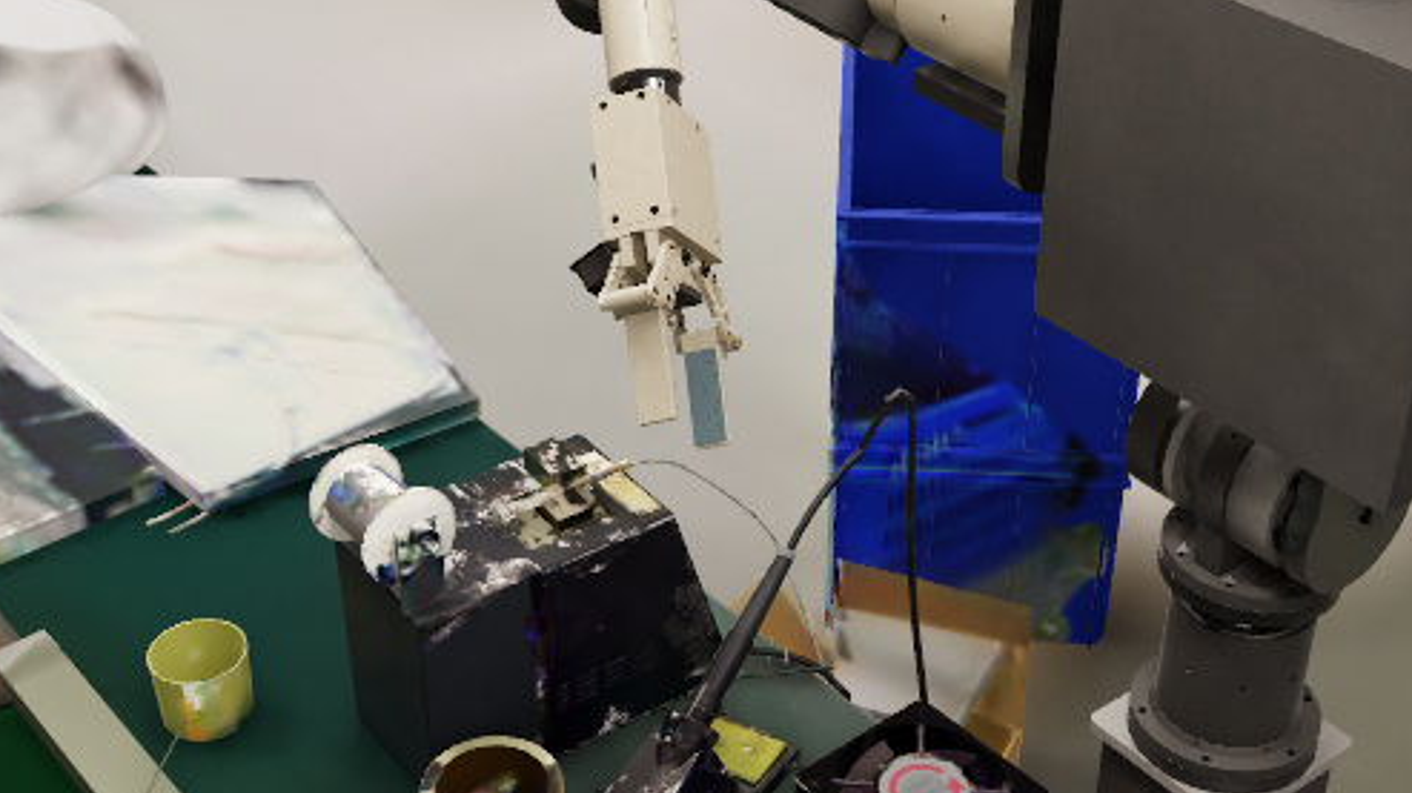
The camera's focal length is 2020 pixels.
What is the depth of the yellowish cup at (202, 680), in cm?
146.0
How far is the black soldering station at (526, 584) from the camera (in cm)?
136.2
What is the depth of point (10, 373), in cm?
176.8
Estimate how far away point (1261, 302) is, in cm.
117.8
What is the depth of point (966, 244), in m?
2.300
